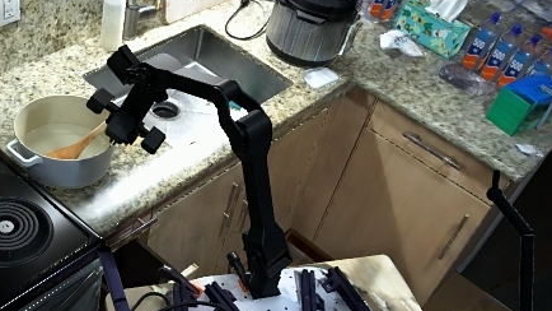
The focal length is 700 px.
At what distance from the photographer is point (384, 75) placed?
233.3 cm

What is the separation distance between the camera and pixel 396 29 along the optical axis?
101.25 inches

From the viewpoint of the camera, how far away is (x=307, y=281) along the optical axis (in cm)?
153.3

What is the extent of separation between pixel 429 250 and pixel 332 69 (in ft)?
2.252

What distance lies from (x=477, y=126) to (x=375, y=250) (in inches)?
22.99

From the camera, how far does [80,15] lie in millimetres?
2026

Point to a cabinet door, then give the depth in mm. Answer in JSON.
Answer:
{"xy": [416, 222], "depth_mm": 2411}

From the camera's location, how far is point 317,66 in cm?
224.8

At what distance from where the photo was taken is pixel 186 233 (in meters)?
2.016

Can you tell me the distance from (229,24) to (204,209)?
66.6 centimetres

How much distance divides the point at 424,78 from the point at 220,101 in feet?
3.924

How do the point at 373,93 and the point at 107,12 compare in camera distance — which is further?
the point at 373,93

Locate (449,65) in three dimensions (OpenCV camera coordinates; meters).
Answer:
(0.532, -0.272, 2.357)

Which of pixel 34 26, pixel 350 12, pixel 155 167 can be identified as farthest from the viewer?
pixel 350 12

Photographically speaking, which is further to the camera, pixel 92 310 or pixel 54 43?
pixel 54 43

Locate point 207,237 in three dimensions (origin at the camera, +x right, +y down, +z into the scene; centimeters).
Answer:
(-21.0, 25.4, 216.2)

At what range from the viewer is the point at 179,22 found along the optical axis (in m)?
2.292

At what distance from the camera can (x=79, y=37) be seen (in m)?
2.071
